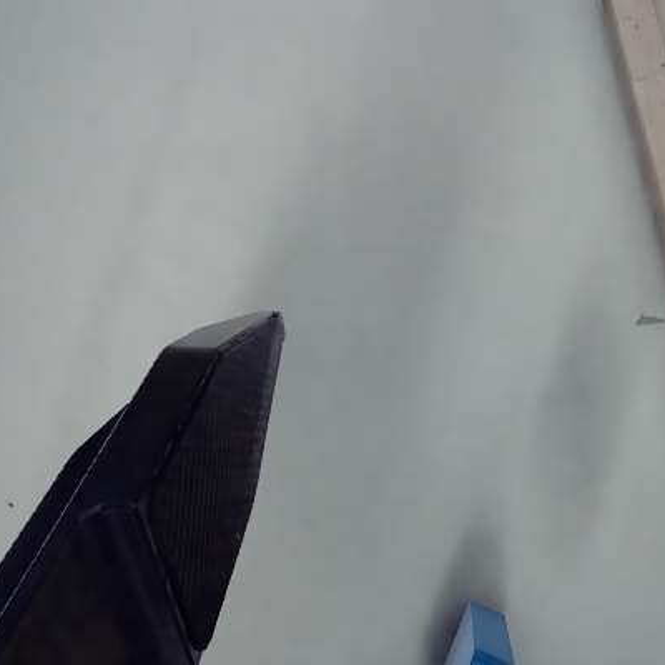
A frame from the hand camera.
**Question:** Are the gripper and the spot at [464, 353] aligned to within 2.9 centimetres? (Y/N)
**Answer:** N

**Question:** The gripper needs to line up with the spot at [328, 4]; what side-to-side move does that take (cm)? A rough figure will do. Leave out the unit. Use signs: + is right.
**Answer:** -5

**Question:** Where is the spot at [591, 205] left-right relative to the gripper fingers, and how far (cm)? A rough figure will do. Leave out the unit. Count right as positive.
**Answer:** 3

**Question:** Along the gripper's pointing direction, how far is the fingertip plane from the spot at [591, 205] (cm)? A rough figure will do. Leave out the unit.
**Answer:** 7

